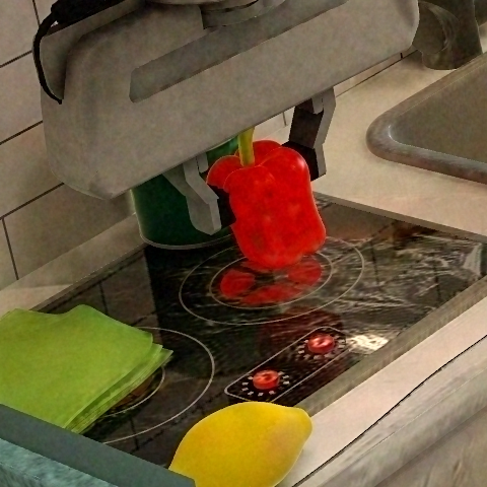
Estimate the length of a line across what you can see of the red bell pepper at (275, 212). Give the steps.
Actual size ≈ 6.5 cm
Endpoints: (238, 137), (300, 260)
Size in pixels = √((300 − 238)² + (260 − 137)²) = 138 px
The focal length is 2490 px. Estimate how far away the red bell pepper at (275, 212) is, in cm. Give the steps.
Distance = focal length × actual size ÷ size in pixels = 2490 × 6.5 ÷ 138 = 117.3 cm
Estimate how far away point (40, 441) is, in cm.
86.7
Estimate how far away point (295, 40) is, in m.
1.152
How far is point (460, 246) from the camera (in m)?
1.215
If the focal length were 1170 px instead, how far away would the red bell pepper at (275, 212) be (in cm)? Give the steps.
Distance = focal length × actual size ÷ size in pixels = 1170 × 6.5 ÷ 138 = 55.1 cm
